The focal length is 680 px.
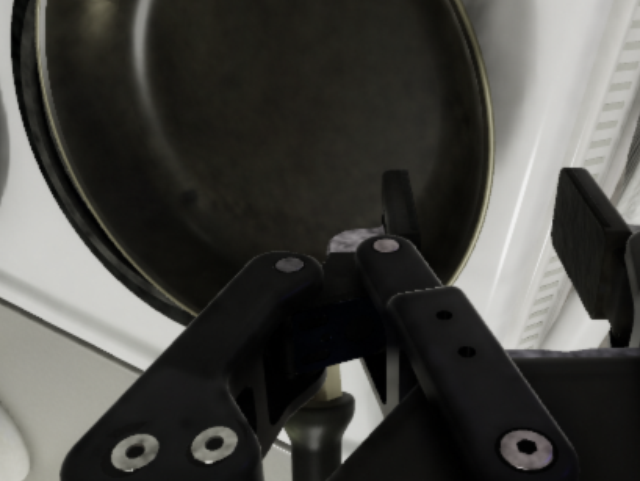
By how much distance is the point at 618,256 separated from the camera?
132 mm

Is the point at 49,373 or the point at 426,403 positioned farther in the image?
the point at 49,373

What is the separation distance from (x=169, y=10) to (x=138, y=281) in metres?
0.161

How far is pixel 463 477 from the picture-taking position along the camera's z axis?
8.1 cm

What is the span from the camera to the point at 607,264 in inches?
5.37

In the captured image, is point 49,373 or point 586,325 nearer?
point 586,325

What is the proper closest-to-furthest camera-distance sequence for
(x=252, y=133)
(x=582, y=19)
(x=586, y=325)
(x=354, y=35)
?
(x=582, y=19)
(x=354, y=35)
(x=252, y=133)
(x=586, y=325)

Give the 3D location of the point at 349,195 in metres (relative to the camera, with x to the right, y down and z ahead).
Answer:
(0.013, -0.019, 0.289)

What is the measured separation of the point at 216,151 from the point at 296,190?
0.043 meters

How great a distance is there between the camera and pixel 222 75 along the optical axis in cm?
29.5

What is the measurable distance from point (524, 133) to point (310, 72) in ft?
0.287

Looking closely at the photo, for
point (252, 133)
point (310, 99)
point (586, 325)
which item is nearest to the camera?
point (310, 99)

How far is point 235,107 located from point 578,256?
18.5cm

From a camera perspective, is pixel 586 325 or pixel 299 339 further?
pixel 586 325

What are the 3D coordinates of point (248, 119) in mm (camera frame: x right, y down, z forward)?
(-31, -52, 298)

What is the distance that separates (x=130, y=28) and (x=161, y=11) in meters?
0.017

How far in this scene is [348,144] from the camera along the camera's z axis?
279 mm

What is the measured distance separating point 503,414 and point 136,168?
0.896 feet

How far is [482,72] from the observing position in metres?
0.201

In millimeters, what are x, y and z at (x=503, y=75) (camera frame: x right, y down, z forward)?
(67, -60, 245)

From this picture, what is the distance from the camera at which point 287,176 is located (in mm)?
301

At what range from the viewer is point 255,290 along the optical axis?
11.6 centimetres

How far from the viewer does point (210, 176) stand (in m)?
0.323
